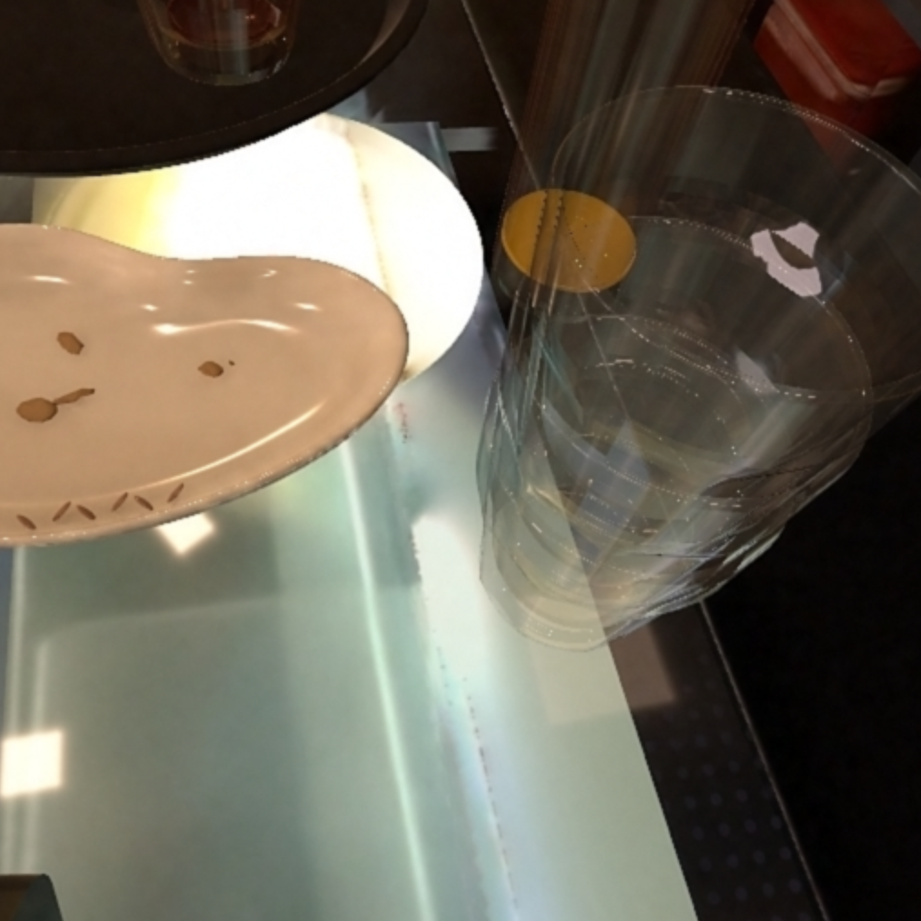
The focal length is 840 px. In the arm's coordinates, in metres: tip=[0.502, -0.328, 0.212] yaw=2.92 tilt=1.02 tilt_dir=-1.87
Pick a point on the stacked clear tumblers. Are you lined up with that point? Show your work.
Stacked clear tumblers: pixel (571, 594)
Spot straight below the gripper: (403, 905)
Offset right in the image ≈ 0.036 m
Offset up in the image ≈ 0.064 m
Image right, in the arm's axes = (cos(yaw), sin(yaw)) = (cos(2.92), sin(2.92)) = (-0.976, 0.220)
Image up, in the arm's axes = (-sin(yaw), cos(yaw)) = (-0.220, -0.976)
Move = offset right × image right + offset up × image up = 0.036 × (-0.976, 0.220) + 0.064 × (-0.220, -0.976) = (-0.049, -0.055) m
Target = tip + move = (0.502, -0.328) + (-0.049, -0.055) = (0.453, -0.383) m
Distance to move = √((-0.049)² + (-0.055)²) = 0.074 m
Lined up (within 0.02 m)? 0.074 ≥ 0.02, so no
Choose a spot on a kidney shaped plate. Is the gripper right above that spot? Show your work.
Kidney shaped plate: pixel (86, 435)
Spot straight below the gripper: (403, 905)
Offset right in the image ≈ -0.107 m
Offset up in the image ≈ 0.129 m
Image right, in the arm's axes = (cos(yaw), sin(yaw)) = (cos(2.92), sin(2.92)) = (-0.976, 0.220)
Image up, in the arm's axes = (-sin(yaw), cos(yaw)) = (-0.220, -0.976)
Move = offset right × image right + offset up × image up = -0.107 × (-0.976, 0.220) + 0.129 × (-0.220, -0.976) = (0.076, -0.149) m
Target = tip + move = (0.502, -0.328) + (0.076, -0.149) = (0.578, -0.477) m
Distance to move = √(0.076² + (-0.149)²) = 0.167 m
Lined up (within 0.02 m)? 0.167 ≥ 0.02, so no
